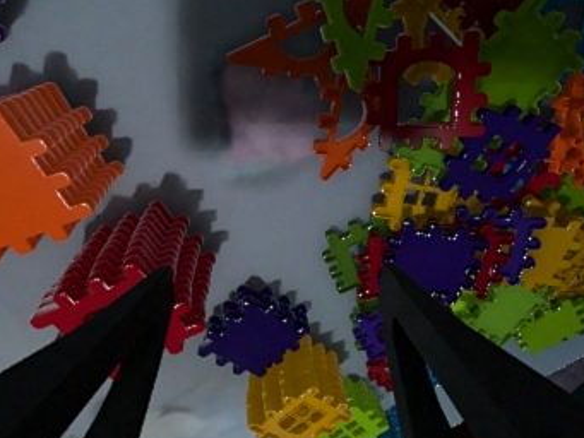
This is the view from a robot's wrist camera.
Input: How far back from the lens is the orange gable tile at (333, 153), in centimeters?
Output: 18.4
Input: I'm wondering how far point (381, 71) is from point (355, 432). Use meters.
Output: 0.276
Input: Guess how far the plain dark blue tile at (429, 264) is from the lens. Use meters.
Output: 0.218
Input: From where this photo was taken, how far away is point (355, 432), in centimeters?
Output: 31.8
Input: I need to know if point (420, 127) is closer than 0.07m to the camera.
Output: nope
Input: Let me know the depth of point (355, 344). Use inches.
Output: 11.0
